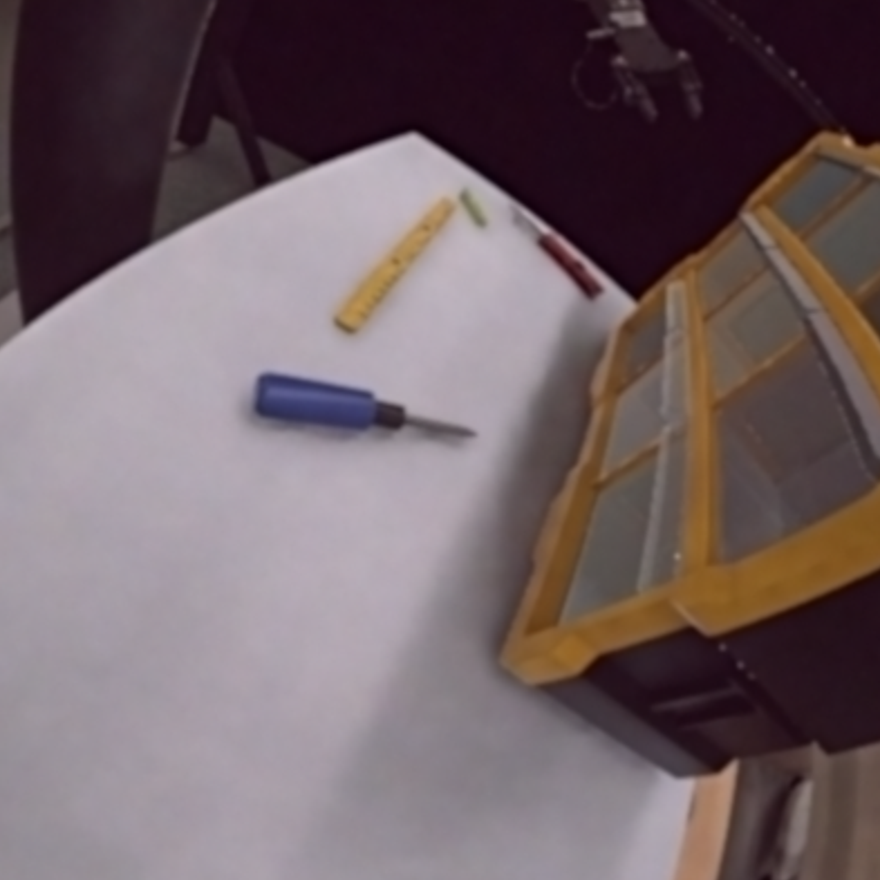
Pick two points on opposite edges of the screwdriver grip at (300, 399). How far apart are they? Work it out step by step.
Physical size ≈ 6.2 cm
Edge pixels: (253, 393), (375, 411)
Size in the image = √((375 − 253)² + (411 − 393)²) = 123 px
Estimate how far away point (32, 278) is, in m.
0.298
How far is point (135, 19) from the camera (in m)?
0.162
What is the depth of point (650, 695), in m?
0.197
